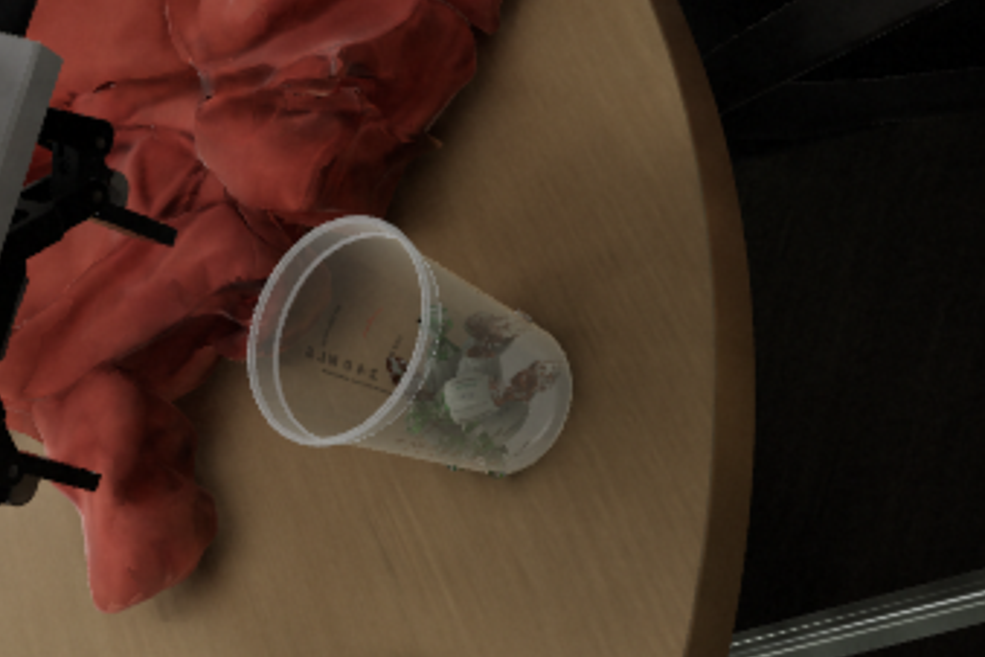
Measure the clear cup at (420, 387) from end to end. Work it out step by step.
True span: about 13.4 cm
Endpoints: (267, 281), (531, 464)
Apparent span = sqrt((531 - 267)^2 + (464 - 281)^2) = 321 px
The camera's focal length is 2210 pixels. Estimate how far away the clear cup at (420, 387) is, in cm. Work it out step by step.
Distance from the camera = focal length * true span / apparent span = 2210 * 13.4 / 321 = 92.3 cm
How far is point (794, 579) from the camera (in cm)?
164.9
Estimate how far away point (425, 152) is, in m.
1.014
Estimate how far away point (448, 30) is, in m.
0.990
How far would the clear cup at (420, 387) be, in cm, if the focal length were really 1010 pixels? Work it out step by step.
Distance from the camera = focal length * true span / apparent span = 1010 * 13.4 / 321 = 42.2 cm
